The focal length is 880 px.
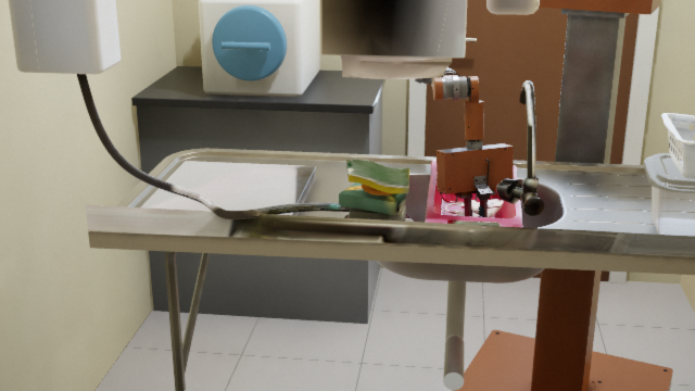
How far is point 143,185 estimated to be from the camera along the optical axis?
2012 millimetres

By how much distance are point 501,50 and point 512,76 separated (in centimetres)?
11.4

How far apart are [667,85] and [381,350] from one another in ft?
5.02

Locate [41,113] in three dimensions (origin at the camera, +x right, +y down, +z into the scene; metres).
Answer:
(-0.874, -0.235, 2.528)

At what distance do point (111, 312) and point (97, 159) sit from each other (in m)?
0.56

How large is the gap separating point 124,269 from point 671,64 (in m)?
2.23

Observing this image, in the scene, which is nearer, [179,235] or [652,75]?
[179,235]

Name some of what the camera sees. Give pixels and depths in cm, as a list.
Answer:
- hose (139, 174): 174.1 cm
- yellow green sponge (389, 180): 170.0 cm
- metallic tap spout (528, 95): 169.3 cm
- tap knob (506, 192): 170.6 cm

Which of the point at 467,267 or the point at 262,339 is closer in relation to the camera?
the point at 467,267

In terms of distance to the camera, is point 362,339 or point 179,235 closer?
point 179,235

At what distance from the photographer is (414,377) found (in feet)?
10.08

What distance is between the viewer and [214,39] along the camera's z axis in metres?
3.12

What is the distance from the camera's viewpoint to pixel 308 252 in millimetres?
1722

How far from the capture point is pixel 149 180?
1.75 m

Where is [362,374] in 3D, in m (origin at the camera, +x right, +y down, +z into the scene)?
(0.051, 0.625, 3.092)

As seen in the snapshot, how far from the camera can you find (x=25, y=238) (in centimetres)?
246.4

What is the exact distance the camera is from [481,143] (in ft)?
6.09

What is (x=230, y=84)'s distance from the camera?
3203 mm
